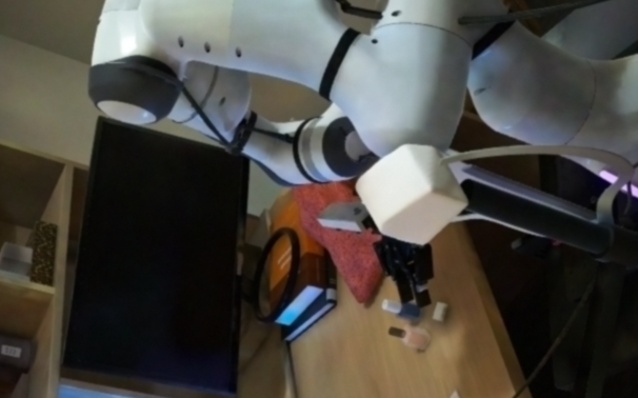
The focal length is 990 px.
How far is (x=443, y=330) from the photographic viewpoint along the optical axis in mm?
1556

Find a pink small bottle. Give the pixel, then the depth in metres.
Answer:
[419, 340], 1.577 metres

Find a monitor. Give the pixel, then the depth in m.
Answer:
(146, 269), 1.890 m

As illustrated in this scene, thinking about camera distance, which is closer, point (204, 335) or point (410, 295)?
point (410, 295)

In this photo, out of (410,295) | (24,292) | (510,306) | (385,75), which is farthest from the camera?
(510,306)

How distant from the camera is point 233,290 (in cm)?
194.5

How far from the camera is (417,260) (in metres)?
1.48

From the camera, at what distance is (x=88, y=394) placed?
174.6cm

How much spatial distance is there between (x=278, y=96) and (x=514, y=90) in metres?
2.29

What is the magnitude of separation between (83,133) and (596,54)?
1.80m

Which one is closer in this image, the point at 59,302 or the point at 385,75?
the point at 385,75

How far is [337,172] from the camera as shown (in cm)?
140.9

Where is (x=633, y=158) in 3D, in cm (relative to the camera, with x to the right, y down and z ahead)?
(35.0, -4.5, 109.7)

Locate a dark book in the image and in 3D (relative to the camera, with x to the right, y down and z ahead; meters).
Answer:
(301, 325), at (-0.035, 0.256, 1.987)

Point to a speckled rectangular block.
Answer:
(39, 274)

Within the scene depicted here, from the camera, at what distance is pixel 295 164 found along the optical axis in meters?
1.45

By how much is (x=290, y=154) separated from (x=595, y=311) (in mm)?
576

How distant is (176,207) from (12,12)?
1301 millimetres

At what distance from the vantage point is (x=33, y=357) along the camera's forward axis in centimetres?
189.2

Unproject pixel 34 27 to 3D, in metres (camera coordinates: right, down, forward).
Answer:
(-0.867, -0.521, 3.010)

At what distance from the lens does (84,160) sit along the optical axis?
8.870 feet
